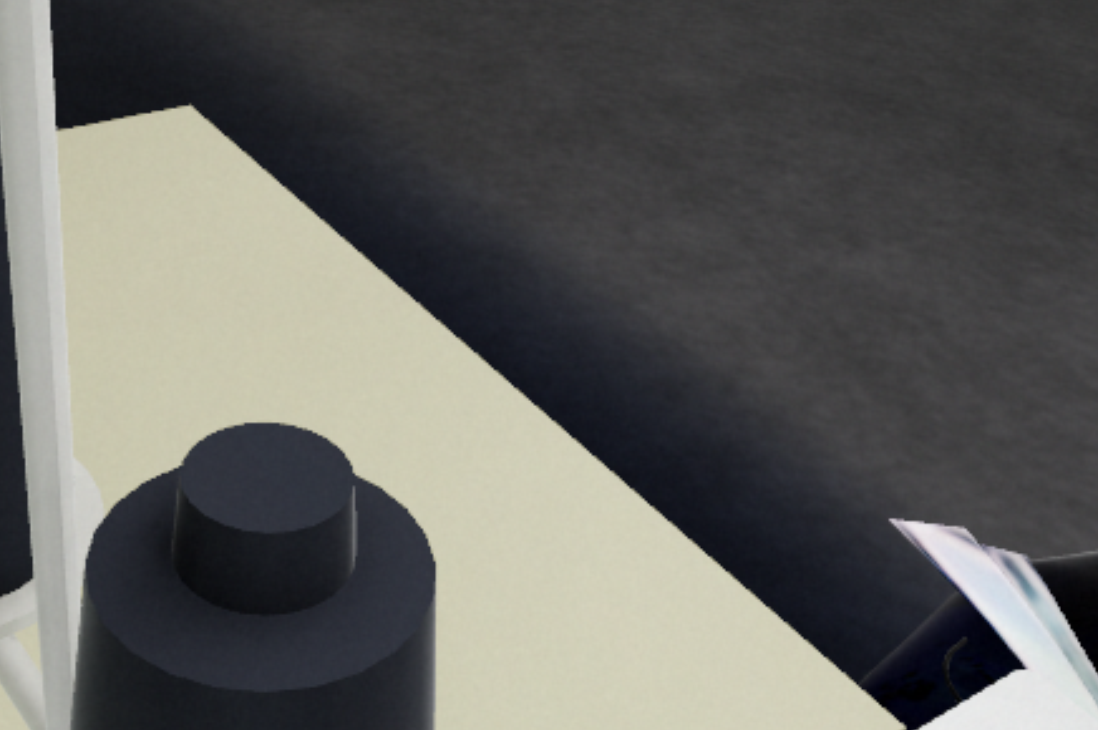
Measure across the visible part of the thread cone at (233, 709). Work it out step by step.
True size ~ 4.9 cm
Opposite edges: (71, 709), (435, 709)
Size in the image = 435 - 71 = 364 px
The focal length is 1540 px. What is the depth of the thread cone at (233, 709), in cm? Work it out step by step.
Depth = focal length * true size / size in the image = 1540 * 4.9 / 364 = 20.7 cm
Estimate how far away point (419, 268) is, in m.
2.398
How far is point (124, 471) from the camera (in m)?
0.797
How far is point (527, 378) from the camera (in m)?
2.198
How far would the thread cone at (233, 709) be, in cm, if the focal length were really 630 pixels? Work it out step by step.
Depth = focal length * true size / size in the image = 630 * 4.9 / 364 = 8.5 cm
